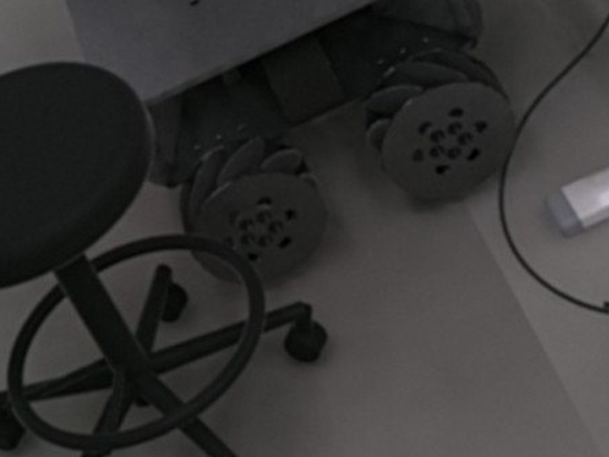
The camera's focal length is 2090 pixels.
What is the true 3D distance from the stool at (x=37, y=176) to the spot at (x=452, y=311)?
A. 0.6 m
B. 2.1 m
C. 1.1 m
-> A
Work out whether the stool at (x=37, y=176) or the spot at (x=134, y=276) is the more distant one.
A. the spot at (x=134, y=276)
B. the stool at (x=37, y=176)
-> A
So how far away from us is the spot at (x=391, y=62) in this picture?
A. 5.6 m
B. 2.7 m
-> B
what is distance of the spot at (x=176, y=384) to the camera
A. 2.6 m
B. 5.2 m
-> A
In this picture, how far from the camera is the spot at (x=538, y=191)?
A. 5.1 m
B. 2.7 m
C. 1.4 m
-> B
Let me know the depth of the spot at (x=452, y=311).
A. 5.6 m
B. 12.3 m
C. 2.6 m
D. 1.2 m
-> C
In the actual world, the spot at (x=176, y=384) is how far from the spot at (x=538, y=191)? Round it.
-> 0.5 m
